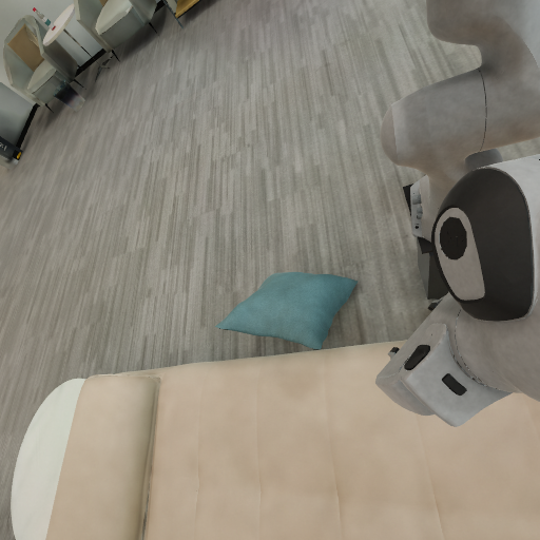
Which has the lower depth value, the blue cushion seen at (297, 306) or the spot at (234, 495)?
the spot at (234, 495)

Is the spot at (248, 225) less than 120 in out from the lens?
yes

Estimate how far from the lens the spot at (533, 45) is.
12.3 in

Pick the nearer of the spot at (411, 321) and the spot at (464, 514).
the spot at (464, 514)

